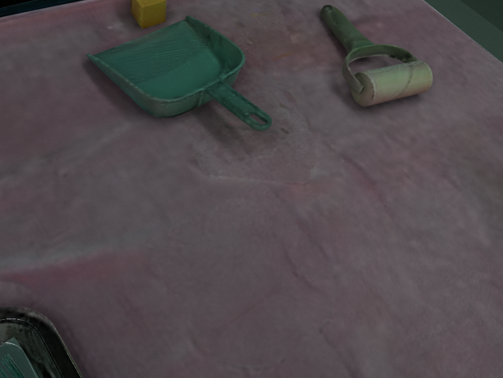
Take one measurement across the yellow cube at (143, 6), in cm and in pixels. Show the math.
True size ≈ 4.7 cm
Opposite edges: (130, 10), (166, 2)
Apparent size = sqrt((166 - 130)^2 + (10 - 2)^2) = 37 px
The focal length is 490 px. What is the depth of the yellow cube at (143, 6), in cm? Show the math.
Depth = focal length * true size / apparent size = 490 * 4.7 / 37 = 62.2 cm
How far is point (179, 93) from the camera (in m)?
0.53
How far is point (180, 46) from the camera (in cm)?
58.0
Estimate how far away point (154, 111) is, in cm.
49.9
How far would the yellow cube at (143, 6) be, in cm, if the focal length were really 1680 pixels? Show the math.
Depth = focal length * true size / apparent size = 1680 * 4.7 / 37 = 213.4 cm
